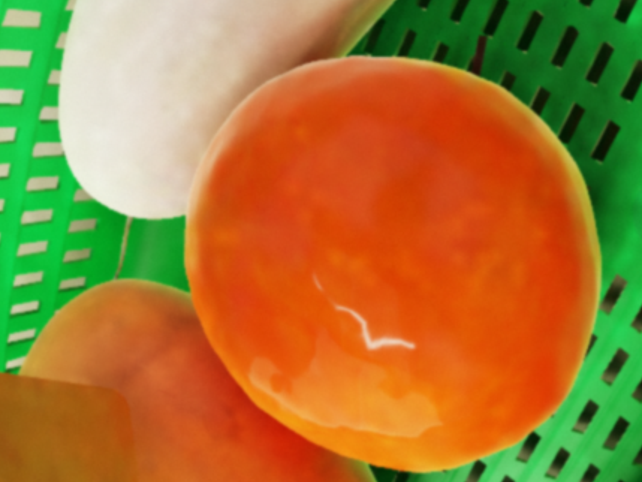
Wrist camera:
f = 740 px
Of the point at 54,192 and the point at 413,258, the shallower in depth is the point at 413,258.
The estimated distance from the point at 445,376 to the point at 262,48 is 5 cm.
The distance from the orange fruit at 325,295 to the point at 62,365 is 6 cm.
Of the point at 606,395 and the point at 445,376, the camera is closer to the point at 445,376.
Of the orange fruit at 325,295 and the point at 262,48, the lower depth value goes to the orange fruit at 325,295.
